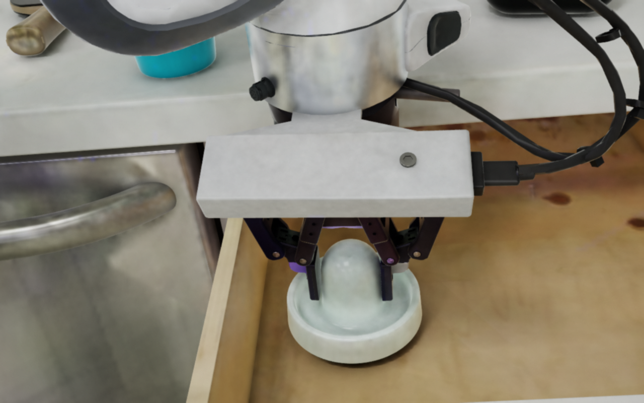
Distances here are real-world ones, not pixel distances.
The straight-line distance between point <160, 120> and point <453, 346> is 27.2cm.
For point <453, 346> versus point <387, 130>, the deeper object is point <453, 346>.
The photo places point <601, 115> at a depth of 74.8cm.
Relative to the camera, point <160, 120> sits at a depth of 50.9cm.
